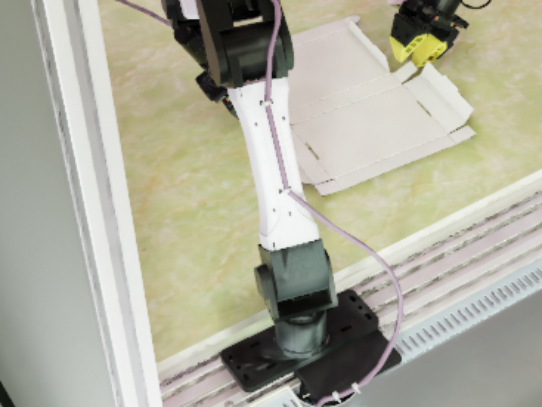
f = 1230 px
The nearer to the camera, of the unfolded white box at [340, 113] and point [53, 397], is point [53, 397].
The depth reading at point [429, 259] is 5.4 ft.
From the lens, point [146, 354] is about 2.9 ft away.
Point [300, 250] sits 4.7 ft from the camera.
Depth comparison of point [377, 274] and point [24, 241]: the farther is point [377, 274].
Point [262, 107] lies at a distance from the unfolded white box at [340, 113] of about 1.5 ft.
